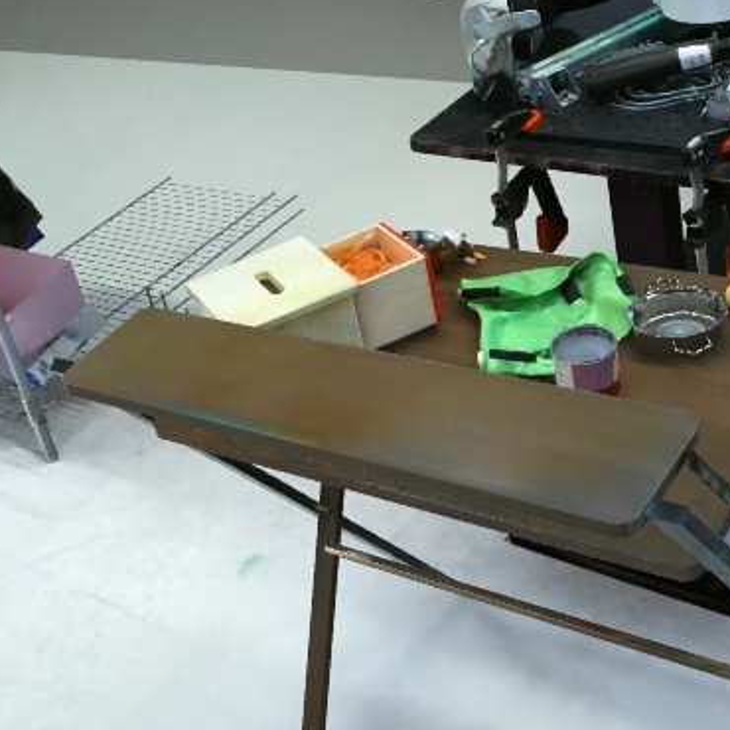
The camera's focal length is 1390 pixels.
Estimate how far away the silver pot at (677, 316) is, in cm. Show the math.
Real size ≈ 10.0 cm
Opposite edges: (627, 308), (721, 331)
Size in pixels = √((721 − 627)² + (331 − 308)²) = 97 px
Depth = focal length × real size / size in pixels = 1390 × 10.0 / 97 = 143.3 cm
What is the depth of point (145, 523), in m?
2.591
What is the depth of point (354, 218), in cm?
346.3
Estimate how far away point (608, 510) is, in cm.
106.8
